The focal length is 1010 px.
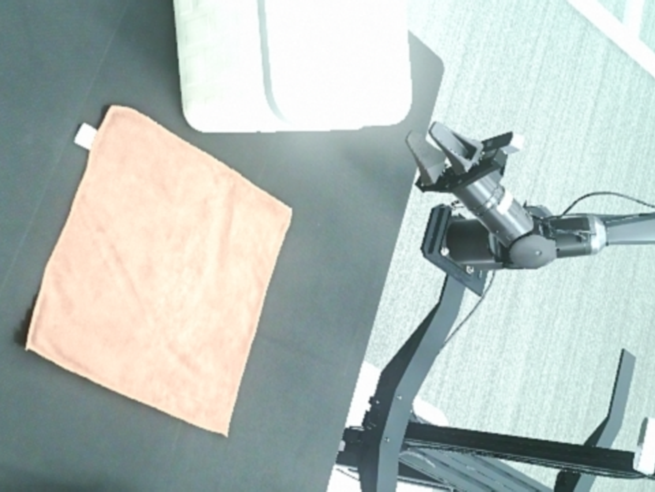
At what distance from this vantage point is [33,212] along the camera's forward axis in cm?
120.0

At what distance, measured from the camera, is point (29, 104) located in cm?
120.0

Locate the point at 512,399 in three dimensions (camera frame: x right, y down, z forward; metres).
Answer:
(0.563, 0.468, 3.087)

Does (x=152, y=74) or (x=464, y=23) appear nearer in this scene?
(x=152, y=74)

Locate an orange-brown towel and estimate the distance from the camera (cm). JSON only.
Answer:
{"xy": [142, 248], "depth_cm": 130.2}

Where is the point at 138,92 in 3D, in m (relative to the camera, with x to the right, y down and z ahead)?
(-0.246, -0.200, 1.307)

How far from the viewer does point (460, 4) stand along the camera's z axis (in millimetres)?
2966

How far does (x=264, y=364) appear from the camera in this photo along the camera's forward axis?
4.726ft

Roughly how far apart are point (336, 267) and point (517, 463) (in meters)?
1.77

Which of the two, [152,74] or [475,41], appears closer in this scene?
[152,74]

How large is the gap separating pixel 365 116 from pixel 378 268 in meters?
0.38

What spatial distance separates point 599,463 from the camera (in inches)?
56.55

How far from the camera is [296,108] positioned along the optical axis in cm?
121.4

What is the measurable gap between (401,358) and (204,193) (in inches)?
20.23

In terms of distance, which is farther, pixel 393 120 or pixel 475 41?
pixel 475 41

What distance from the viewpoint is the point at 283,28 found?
1.20 meters

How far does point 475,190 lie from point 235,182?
0.33 meters

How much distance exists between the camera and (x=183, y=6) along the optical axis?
1.32 m
